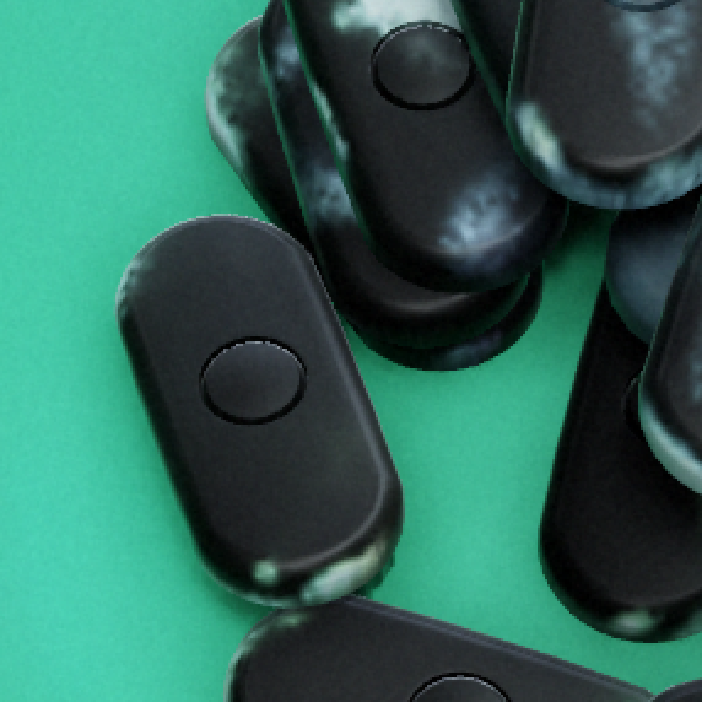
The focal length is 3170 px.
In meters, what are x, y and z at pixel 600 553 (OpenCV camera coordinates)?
(0.023, 0.019, 0.298)

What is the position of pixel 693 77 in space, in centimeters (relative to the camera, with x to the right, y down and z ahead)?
(3.1, -2.5, 28.7)

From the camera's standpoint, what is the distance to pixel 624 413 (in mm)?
306

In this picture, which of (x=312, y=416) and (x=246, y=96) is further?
(x=246, y=96)

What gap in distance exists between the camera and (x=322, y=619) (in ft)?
0.969

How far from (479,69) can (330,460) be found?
0.130 feet

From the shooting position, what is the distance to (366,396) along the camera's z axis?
0.999ft

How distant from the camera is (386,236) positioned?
0.303 m

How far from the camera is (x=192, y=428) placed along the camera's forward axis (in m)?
0.302

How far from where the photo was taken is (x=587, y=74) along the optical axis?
0.288m

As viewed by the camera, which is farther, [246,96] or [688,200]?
[246,96]

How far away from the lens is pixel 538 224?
0.302 meters

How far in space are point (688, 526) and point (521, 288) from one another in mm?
29

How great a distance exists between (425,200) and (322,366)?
0.019 metres

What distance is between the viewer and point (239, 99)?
32.4 centimetres

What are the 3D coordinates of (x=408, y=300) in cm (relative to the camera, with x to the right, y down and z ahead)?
(0.6, -0.5, 30.5)

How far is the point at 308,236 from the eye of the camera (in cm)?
31.6

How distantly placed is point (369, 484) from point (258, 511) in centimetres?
1.1

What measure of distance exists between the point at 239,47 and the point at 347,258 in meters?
0.031

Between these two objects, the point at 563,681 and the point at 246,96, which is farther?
the point at 246,96

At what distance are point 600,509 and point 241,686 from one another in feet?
0.124
